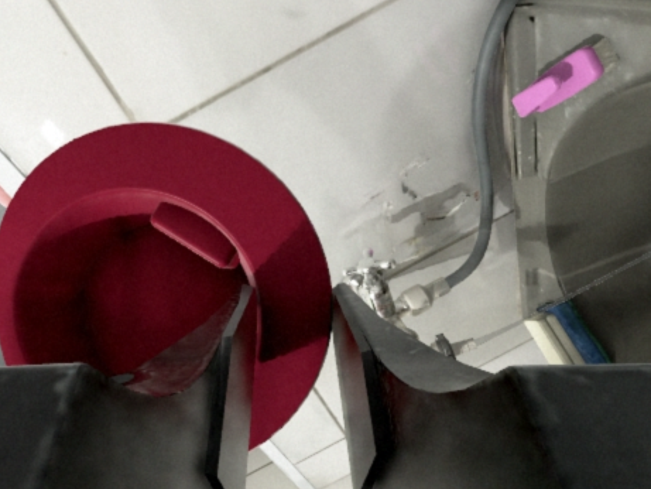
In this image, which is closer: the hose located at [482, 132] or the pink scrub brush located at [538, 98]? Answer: pink scrub brush
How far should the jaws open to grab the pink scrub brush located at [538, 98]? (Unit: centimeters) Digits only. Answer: 3.0
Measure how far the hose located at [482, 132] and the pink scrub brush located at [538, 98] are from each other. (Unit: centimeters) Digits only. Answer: 9.4
